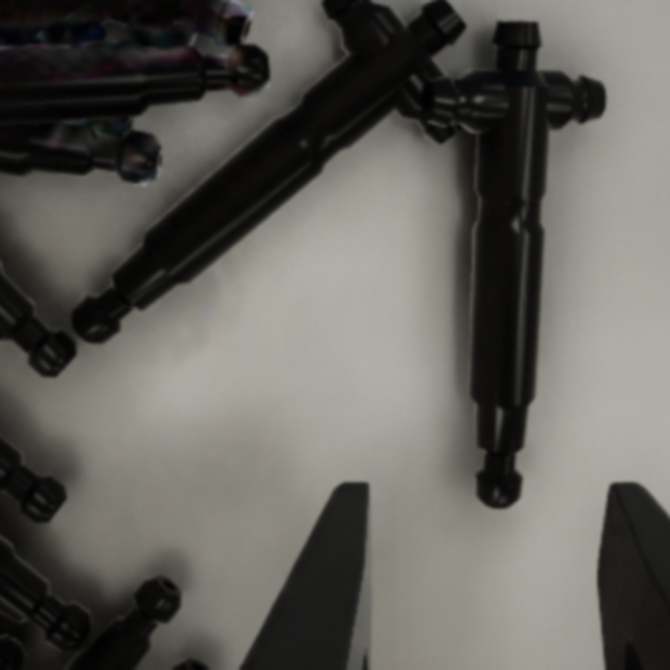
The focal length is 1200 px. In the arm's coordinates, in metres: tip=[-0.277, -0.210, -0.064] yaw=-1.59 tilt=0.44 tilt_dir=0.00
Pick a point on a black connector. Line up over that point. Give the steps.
Black connector: at (122, 654)
Where the gripper would land: (472, 433)
Offset right in the picture ≈ -0.042 m
Offset up in the picture ≈ -0.027 m
Picture right, in the arm's axes = (cos(yaw), sin(yaw)) = (cos(-1.59), sin(-1.59)) = (-0.019, -1.000)
Picture up, in the arm's axes = (-sin(yaw), cos(yaw)) = (1.000, -0.019)
Move = offset right · picture right + offset up · picture up = -0.042 · (-0.019, -1.000) + (-0.027) · (1.000, -0.019) = (-0.026, 0.043) m
New position = tip + move = (-0.277, -0.210) + (-0.026, 0.043) = (-0.303, -0.167) m
Distance to move = √((-0.026)² + 0.043²) = 0.050 m
Lined up to begin with (within 0.02 m)? 0.050 ≥ 0.02, so no
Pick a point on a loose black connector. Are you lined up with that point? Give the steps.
Loose black connector: at (507, 241)
Where the gripper would land: (472, 433)
Offset right in the picture ≈ 0.003 m
Offset up in the picture ≈ 0.026 m
Picture right, in the arm's axes = (cos(yaw), sin(yaw)) = (cos(-1.59), sin(-1.59)) = (-0.019, -1.000)
Picture up, in the arm's axes = (-sin(yaw), cos(yaw)) = (1.000, -0.019)
Move = offset right · picture right + offset up · picture up = 0.003 · (-0.019, -1.000) + 0.026 · (1.000, -0.019) = (0.026, -0.003) m
New position = tip + move = (-0.277, -0.210) + (0.026, -0.003) = (-0.251, -0.213) m
Distance to move = √(0.026² + (-0.003)²) = 0.026 m
Lined up (within 0.02 m)? 0.026 ≥ 0.02, so no
